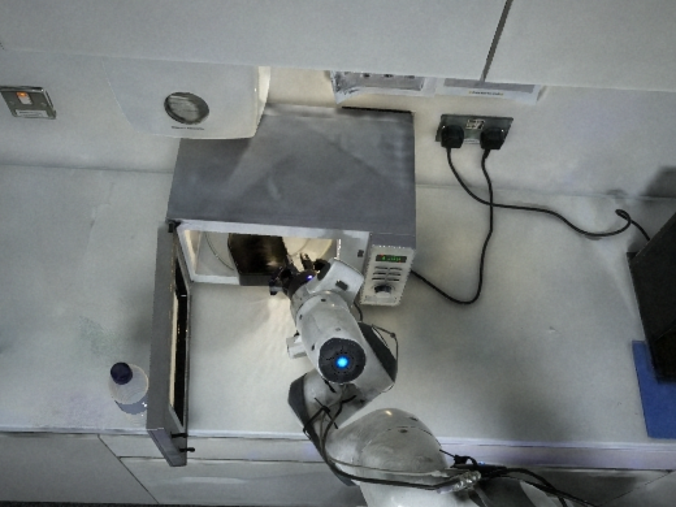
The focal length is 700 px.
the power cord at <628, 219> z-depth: 1.47 m
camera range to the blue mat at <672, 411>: 1.34 m
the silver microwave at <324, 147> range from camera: 1.29 m
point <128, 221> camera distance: 1.49 m
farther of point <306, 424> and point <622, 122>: point <622, 122>
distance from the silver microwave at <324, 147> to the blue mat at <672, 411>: 0.85 m
